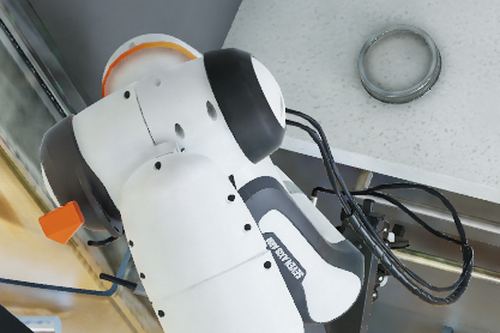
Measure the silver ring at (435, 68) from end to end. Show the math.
Actual size ≈ 8.6 cm
Endpoints: (362, 82), (436, 45)
Size in pixels = √((436 − 362)² + (82 − 45)²) = 83 px
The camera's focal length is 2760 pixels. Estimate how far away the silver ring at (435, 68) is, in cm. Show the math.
Distance from the camera = focal length × actual size / size in pixels = 2760 × 8.6 / 83 = 286.0 cm
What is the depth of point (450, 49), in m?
2.903
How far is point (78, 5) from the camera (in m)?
2.615
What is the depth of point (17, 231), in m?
2.788
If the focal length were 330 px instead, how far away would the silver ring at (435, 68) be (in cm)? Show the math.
Distance from the camera = focal length × actual size / size in pixels = 330 × 8.6 / 83 = 34.2 cm
